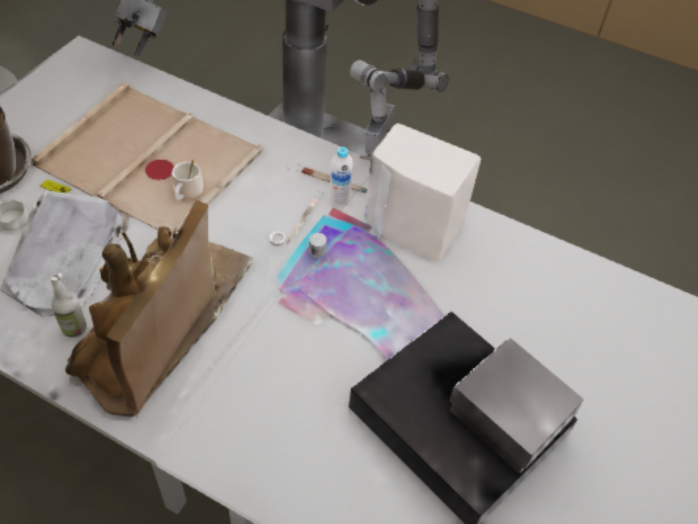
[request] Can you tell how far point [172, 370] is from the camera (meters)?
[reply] 1.96
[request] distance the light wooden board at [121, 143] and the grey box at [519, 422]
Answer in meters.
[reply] 1.53
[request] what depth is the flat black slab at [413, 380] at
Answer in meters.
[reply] 1.88
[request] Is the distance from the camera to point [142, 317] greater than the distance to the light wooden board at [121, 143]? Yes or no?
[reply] no
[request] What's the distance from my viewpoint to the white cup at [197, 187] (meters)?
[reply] 2.31
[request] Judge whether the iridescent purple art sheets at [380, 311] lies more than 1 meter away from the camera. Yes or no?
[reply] yes
